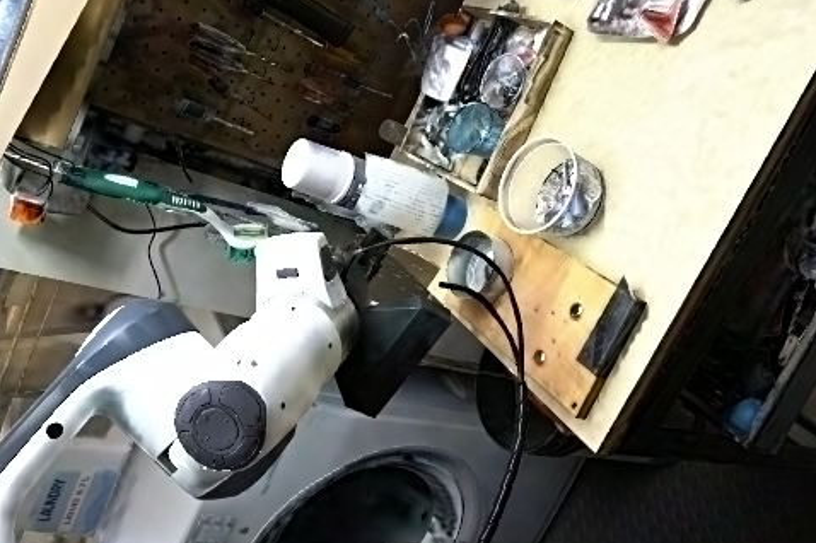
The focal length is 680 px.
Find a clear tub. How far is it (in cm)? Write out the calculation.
Position in the image: (528, 202)
Endpoints: (508, 160), (589, 226)
Apparent span = sqrt((589 - 508)^2 + (226 - 160)^2) = 104 px
Real span: about 12.2 cm
Depth = focal length * real span / apparent span = 680 * 12.2 / 104 = 79.8 cm
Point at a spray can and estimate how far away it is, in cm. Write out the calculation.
Position in the image: (386, 183)
Endpoints: (394, 226), (415, 169)
Apparent span = sqrt((415 - 394)^2 + (226 - 169)^2) = 61 px
Real span: about 8.0 cm
Depth = focal length * real span / apparent span = 680 * 8.0 / 61 = 89.2 cm
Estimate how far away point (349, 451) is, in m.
1.302
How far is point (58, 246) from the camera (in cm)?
99.4
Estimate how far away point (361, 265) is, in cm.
69.0
